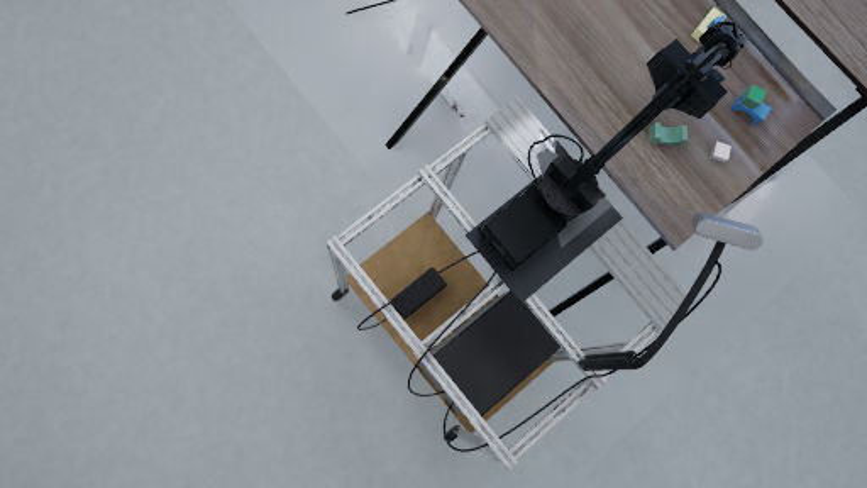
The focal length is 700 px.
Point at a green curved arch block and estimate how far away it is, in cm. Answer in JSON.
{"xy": [661, 136], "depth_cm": 130.3}
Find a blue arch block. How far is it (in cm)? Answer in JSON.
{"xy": [759, 112], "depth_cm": 131.7}
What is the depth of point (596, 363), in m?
1.135
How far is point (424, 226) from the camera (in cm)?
180.6
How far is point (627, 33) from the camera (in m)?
1.354
